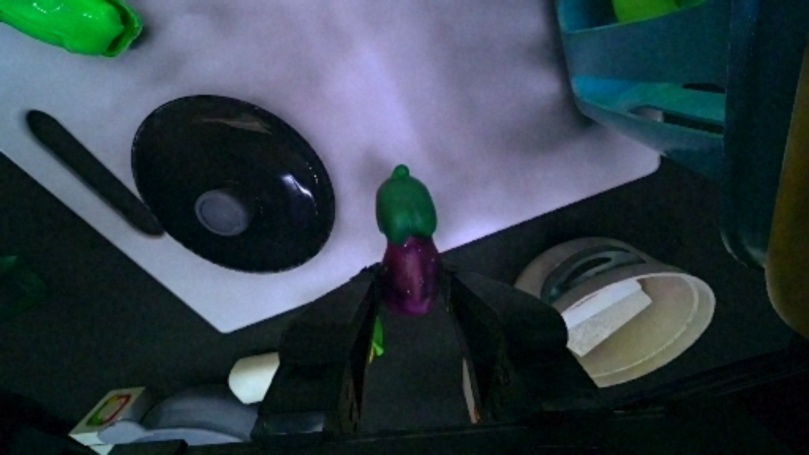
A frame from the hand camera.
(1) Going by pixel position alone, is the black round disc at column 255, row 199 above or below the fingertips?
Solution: Above.
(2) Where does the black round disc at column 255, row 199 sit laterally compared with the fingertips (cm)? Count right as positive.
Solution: -9.2
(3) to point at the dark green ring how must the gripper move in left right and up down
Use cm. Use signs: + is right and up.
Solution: [-28.4, -2.7]
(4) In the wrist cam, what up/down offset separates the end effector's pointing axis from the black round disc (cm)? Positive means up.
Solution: +3.9
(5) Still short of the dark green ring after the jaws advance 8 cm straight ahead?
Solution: No.
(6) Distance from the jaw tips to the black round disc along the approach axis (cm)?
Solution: 1.7
